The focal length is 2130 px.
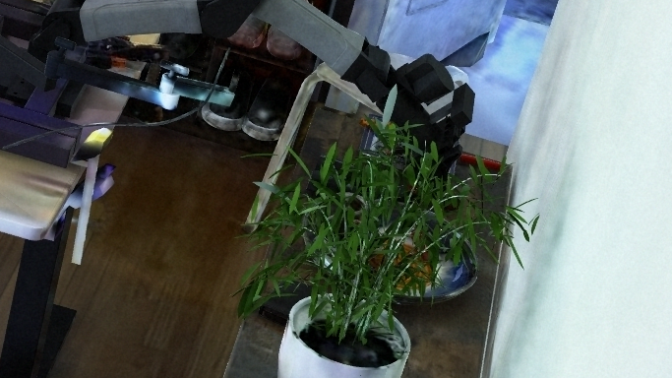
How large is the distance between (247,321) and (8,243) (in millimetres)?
1478

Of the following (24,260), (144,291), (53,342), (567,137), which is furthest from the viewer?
(144,291)

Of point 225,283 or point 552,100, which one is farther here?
point 225,283

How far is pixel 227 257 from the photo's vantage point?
465.0 centimetres

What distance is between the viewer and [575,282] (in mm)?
2479

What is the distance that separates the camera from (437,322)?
3242 millimetres

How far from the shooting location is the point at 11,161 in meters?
3.332

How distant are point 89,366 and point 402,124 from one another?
1.064 metres

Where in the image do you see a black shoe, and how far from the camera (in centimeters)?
[276,84], 509.0 centimeters

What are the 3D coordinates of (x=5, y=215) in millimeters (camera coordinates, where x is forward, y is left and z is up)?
(3202, 494, -39)

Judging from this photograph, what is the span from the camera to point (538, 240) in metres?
3.021

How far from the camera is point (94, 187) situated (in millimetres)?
3403

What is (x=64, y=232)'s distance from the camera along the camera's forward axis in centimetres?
365.4

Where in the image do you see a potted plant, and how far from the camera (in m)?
(356, 371), 2.802 m

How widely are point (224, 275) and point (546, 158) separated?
1463mm

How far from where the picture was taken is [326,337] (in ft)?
9.359

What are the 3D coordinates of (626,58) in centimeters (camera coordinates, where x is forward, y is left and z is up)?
(262.0, -35.7, 16.1)

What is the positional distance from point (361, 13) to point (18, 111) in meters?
1.942

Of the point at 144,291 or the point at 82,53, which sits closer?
the point at 82,53
